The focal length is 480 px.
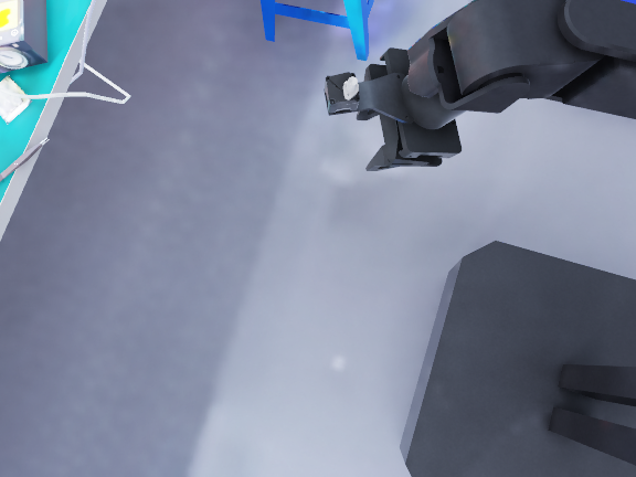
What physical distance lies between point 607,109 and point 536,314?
2.554 feet

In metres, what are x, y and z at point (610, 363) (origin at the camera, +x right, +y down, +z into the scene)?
(0.632, 0.271, 1.064)

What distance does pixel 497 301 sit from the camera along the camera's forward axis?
3.667ft

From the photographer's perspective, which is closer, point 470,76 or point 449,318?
point 470,76

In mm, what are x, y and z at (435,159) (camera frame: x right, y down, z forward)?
(115, -78, 478)

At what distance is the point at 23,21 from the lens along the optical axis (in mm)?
712

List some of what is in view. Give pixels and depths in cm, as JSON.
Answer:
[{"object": "tweezers", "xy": [31, 151], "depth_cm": 71.6}]

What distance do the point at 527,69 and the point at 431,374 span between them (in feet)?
2.825

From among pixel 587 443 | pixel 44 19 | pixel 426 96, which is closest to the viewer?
pixel 426 96

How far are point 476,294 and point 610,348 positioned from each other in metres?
0.298

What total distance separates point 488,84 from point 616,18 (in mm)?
101

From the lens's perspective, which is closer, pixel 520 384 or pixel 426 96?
pixel 426 96

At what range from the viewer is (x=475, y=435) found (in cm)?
105.6

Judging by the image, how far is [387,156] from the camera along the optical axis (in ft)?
1.475

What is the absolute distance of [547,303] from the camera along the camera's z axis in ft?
3.631

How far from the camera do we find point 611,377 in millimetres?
852

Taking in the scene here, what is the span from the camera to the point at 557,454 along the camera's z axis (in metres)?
1.033

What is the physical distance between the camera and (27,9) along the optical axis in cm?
72.6
